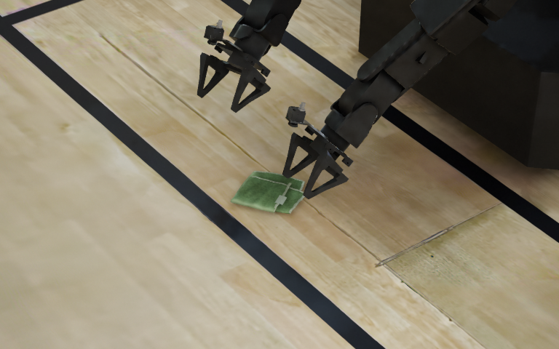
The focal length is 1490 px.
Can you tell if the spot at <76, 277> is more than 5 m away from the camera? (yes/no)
no
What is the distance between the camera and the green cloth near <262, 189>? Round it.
approximately 2.7 m
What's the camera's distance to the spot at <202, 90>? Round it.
approximately 2.8 m
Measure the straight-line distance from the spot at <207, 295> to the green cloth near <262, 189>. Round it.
approximately 0.3 m
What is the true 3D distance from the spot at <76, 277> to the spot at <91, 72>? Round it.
approximately 0.6 m
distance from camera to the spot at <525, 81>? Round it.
approximately 2.6 m
